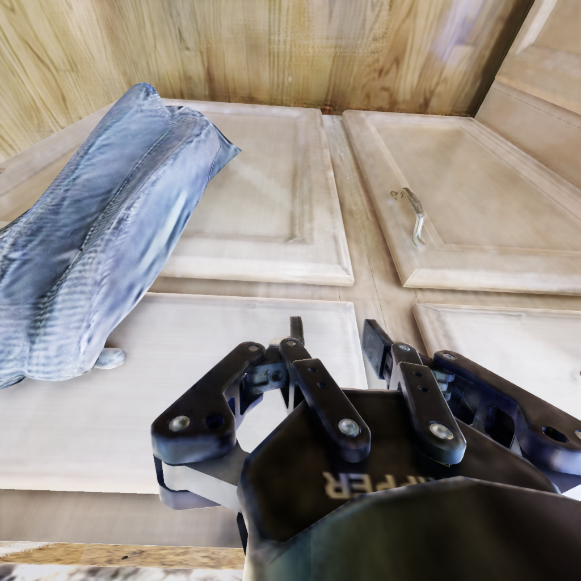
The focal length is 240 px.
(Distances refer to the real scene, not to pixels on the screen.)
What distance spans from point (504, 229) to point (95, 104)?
3.459 feet

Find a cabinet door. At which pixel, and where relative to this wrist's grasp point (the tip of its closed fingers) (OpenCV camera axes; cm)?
(470,239), offset (18.3, -8.8, 11.5)

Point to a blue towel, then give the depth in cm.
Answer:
(114, 222), 15.9 cm

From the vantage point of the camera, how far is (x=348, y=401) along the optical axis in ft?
0.247

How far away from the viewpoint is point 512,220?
0.314 metres

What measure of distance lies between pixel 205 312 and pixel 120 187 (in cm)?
13.2

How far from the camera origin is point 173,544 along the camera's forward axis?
128 mm

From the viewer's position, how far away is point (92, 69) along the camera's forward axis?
657 millimetres

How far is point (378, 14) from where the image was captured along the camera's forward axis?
22.37 inches

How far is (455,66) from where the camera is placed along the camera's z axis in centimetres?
63.3

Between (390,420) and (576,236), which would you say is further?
(576,236)

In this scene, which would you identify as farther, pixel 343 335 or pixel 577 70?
pixel 577 70

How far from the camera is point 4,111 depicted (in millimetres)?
737

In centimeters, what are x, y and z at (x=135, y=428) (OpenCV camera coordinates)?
(-9.2, 8.2, 14.3)

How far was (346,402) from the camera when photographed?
0.246ft

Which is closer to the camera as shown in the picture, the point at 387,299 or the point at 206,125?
the point at 387,299

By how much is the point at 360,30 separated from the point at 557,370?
0.804 meters

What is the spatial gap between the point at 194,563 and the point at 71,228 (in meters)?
0.329

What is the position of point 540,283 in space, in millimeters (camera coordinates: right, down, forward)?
(248, -7, 240)
